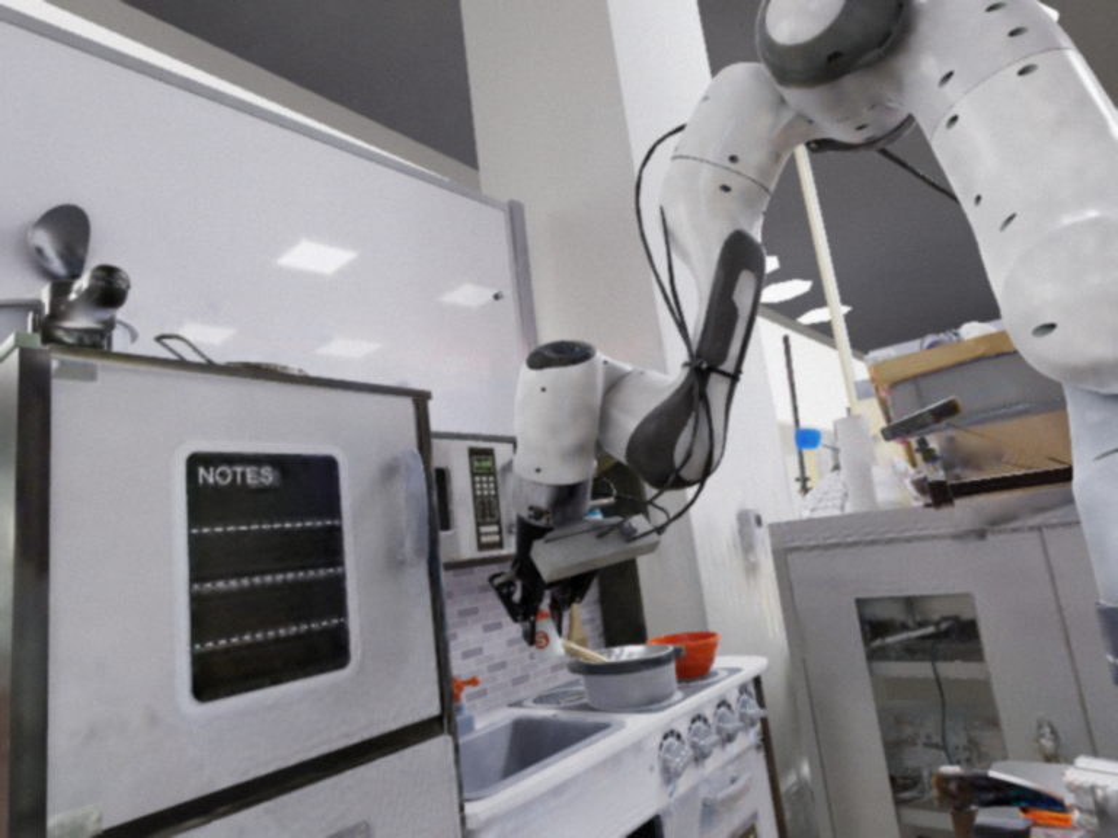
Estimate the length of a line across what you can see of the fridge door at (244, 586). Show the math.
Physical span: about 27.6 cm
Endpoints: (243, 781), (247, 379)
Span in pixels = sqrt((247 - 243)^2 + (781 - 379)^2) = 402 px
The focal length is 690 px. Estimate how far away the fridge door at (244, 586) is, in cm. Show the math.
Distance from the camera = focal length * physical span / span in pixels = 690 * 27.6 / 402 = 47.4 cm
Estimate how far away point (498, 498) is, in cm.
90.8
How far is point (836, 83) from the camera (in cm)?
58.4
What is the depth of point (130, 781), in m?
0.405
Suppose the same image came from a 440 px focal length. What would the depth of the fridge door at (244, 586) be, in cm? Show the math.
Distance from the camera = focal length * physical span / span in pixels = 440 * 27.6 / 402 = 30.2 cm
